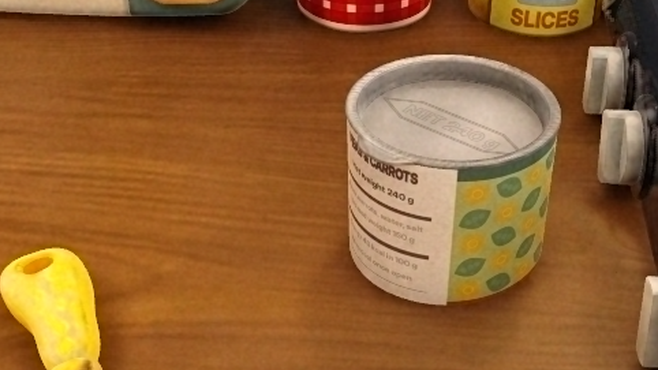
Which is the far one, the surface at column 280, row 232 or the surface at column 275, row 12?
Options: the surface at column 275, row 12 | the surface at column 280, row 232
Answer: the surface at column 275, row 12
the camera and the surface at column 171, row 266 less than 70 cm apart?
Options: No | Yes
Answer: Yes
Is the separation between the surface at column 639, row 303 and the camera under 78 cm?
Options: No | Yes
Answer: Yes
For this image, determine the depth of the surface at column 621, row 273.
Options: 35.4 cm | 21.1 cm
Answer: 35.4 cm
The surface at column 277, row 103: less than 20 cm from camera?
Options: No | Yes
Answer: No
